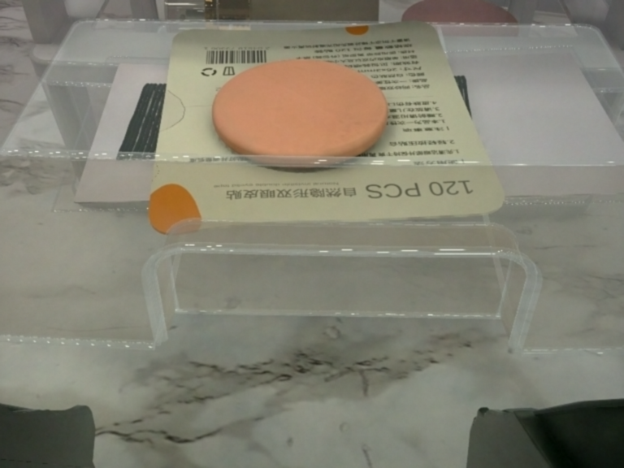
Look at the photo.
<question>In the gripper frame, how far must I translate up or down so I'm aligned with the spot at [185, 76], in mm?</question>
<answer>up by 19mm</answer>
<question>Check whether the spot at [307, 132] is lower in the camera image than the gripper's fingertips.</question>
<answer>no</answer>
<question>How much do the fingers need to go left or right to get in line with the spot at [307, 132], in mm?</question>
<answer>right by 3mm</answer>
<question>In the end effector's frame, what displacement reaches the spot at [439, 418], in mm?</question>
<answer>right by 47mm / down by 86mm / forward by 103mm</answer>
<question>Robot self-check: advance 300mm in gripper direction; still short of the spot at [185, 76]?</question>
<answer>no</answer>
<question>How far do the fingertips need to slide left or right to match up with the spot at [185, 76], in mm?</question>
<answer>left by 39mm</answer>
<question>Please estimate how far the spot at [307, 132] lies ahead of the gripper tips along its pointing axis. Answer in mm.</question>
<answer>112mm</answer>
